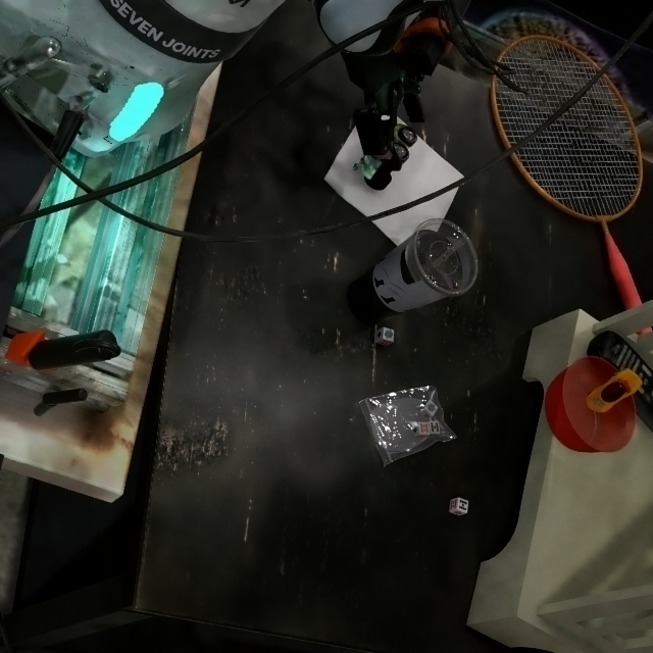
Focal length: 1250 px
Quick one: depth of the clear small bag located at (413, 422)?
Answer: 1.46 m
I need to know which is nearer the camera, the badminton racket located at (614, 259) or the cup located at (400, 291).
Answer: the cup
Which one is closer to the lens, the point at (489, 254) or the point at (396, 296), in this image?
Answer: the point at (396, 296)
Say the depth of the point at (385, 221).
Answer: 1.55 m
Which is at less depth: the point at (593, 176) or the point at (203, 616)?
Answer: the point at (203, 616)
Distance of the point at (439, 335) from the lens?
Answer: 1.55 m
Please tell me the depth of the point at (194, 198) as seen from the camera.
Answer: 1.41 m
